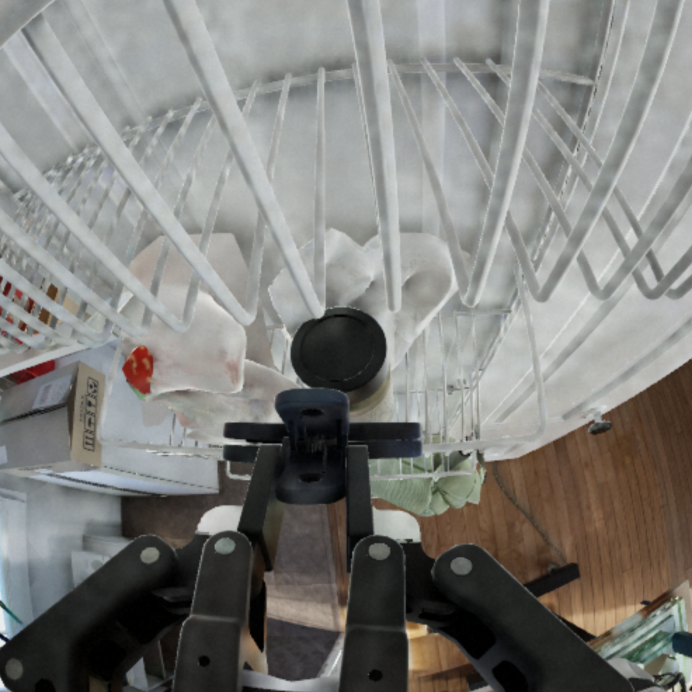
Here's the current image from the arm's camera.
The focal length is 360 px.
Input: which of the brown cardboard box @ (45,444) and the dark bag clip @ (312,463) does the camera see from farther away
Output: the brown cardboard box
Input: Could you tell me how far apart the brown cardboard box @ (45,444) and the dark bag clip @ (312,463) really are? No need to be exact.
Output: roughly 39 inches
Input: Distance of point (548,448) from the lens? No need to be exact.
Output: roughly 53 inches
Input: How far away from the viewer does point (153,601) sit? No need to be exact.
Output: roughly 3 inches
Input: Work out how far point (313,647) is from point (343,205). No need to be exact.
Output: roughly 64 inches
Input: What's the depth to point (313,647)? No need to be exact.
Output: roughly 44 inches
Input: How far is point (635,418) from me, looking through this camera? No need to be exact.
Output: roughly 51 inches
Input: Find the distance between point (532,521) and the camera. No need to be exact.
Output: roughly 48 inches
